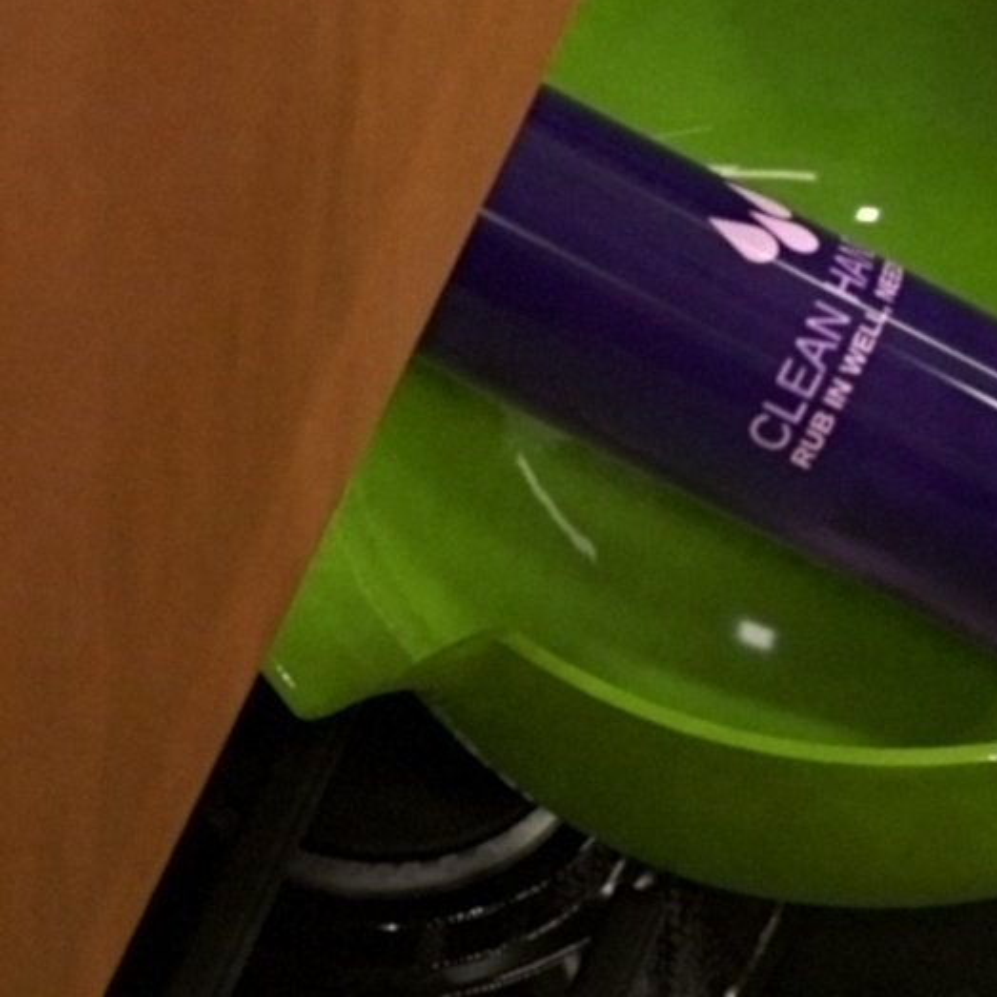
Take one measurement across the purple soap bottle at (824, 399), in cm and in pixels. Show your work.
Real size ≈ 4.7 cm
Edges: (757, 531), (895, 263)
Size in pixels = sqrt((895 - 757)^2 + (531 - 263)^2) = 301 px
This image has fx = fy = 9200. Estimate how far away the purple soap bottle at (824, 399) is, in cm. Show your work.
Depth = focal length * real size / size in pixels = 9200 * 4.7 / 301 = 143.7 cm
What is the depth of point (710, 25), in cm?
149.7
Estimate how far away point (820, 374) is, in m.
1.425
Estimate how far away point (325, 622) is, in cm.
138.2
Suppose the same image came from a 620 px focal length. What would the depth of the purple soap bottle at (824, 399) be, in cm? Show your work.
Depth = focal length * real size / size in pixels = 620 * 4.7 / 301 = 9.7 cm
